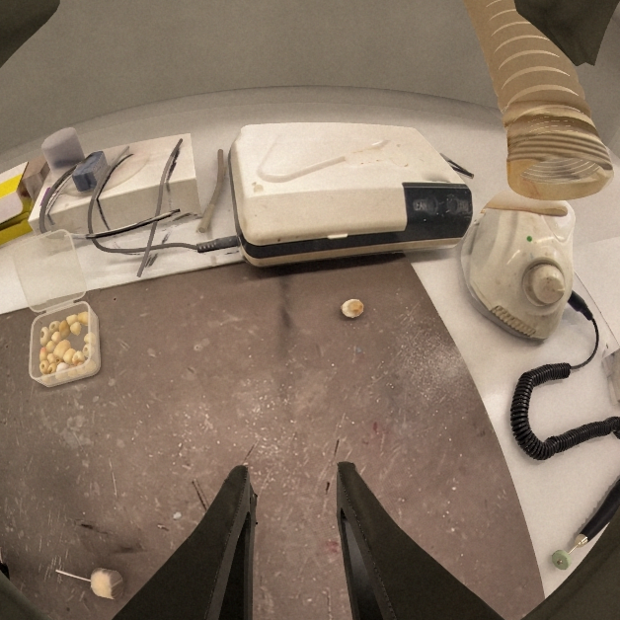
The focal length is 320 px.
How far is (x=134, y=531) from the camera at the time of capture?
14.6 centimetres

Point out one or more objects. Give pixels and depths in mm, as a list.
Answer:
- rounded white machine (515, 281): 230 mm
- black coiled handpiece cord (529, 447): 191 mm
- grey cable (63, 176): 220 mm
- black rotary handpiece (611, 502): 156 mm

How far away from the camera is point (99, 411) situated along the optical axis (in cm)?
18.3

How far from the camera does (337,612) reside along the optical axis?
0.134 meters

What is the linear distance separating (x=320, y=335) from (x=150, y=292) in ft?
0.454

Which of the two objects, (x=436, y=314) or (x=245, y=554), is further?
(x=436, y=314)

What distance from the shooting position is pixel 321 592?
0.464 ft

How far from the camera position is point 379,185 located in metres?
0.230

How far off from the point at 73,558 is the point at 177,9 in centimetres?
64.9

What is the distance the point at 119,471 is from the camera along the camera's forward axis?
0.165 metres

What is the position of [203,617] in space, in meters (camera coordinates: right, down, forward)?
(-0.018, 0.051, 0.034)

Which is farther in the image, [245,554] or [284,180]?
[284,180]

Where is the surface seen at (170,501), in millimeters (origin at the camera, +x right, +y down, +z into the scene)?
(-86, 117, 162)

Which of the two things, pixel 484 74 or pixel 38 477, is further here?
pixel 484 74

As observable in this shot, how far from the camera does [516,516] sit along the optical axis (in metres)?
0.170

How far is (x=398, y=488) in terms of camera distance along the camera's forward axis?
18.1 cm

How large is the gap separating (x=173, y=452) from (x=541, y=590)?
296 millimetres

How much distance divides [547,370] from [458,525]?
152 millimetres
